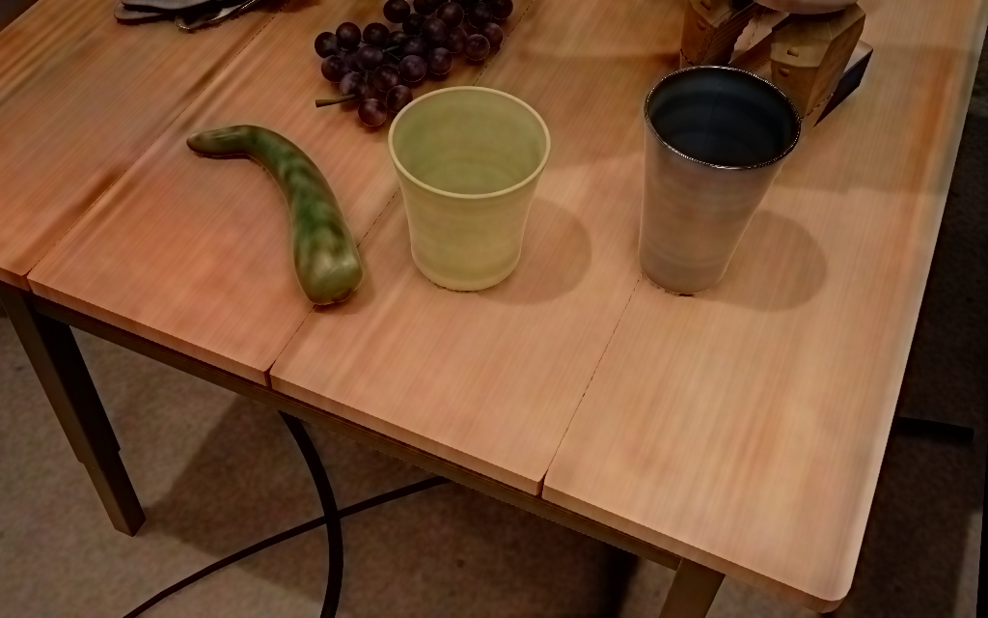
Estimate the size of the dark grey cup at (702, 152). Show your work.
True span: about 11.5 cm
Edges: (640, 265), (748, 71)
Span in the image = sqrt((748 - 640)^2 + (265 - 71)^2) = 222 px
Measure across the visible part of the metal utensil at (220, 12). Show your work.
True span: about 5.1 cm
Edges: (175, 24), (251, 5)
Span in the image = sqrt((251 - 175)^2 + (24 - 5)^2) = 78 px
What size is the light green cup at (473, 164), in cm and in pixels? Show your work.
True span: about 10.4 cm
Edges: (456, 87), (500, 281)
Span in the image = sqrt((500 - 456)^2 + (281 - 87)^2) = 199 px
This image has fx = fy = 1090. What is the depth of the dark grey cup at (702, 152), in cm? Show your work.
Distance = focal length * true span / span in the image = 1090 * 11.5 / 222 = 56.5 cm
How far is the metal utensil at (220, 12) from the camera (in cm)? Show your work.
Distance = focal length * true span / span in the image = 1090 * 5.1 / 78 = 71.3 cm
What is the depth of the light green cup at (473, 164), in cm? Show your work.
Distance = focal length * true span / span in the image = 1090 * 10.4 / 199 = 57.0 cm
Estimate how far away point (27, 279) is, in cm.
57.5
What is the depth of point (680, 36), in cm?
73.0
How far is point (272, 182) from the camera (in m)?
0.626
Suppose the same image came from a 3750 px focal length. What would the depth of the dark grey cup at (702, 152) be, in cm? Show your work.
Distance = focal length * true span / span in the image = 3750 * 11.5 / 222 = 194.3 cm
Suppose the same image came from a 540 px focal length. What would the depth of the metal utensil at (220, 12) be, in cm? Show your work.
Distance = focal length * true span / span in the image = 540 * 5.1 / 78 = 35.3 cm
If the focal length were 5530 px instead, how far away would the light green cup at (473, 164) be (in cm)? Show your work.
Distance = focal length * true span / span in the image = 5530 * 10.4 / 199 = 289.0 cm
